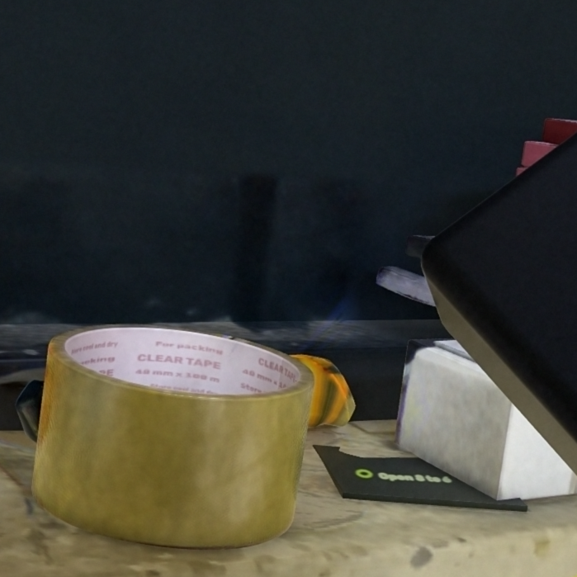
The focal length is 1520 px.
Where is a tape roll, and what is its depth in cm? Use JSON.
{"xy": [148, 413], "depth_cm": 46.5}
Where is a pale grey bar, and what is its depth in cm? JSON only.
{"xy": [415, 290], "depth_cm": 67.8}
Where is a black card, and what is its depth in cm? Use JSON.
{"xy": [377, 477], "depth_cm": 57.7}
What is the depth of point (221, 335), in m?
0.544
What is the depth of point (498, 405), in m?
0.568
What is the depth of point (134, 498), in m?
0.470
